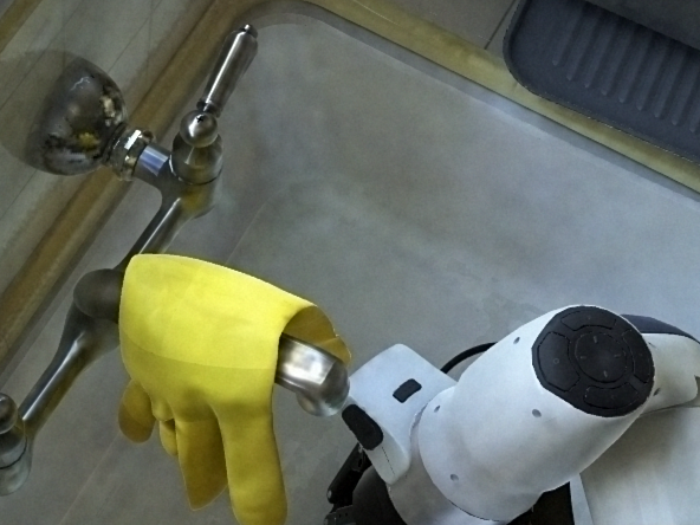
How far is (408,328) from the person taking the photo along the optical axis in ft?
4.66

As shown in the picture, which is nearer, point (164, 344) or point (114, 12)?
point (164, 344)

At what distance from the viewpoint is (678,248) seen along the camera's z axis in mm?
1356

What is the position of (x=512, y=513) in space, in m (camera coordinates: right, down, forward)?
(0.096, 0.148, 1.114)

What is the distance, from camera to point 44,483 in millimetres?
1245

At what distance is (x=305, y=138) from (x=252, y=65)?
79mm

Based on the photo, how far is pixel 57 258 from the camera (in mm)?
1216

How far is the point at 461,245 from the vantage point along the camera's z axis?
4.691 feet

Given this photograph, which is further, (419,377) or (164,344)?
(419,377)

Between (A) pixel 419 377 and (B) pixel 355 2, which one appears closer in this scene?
(A) pixel 419 377

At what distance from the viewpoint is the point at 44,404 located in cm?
102.0

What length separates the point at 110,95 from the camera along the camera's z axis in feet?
3.60

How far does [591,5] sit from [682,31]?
0.242 ft

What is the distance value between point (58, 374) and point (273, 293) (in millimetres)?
132

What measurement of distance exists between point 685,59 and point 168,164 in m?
0.41

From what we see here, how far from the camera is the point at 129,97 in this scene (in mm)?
1246

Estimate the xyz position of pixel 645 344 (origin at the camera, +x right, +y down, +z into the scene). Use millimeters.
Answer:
(165, 46, 1056)
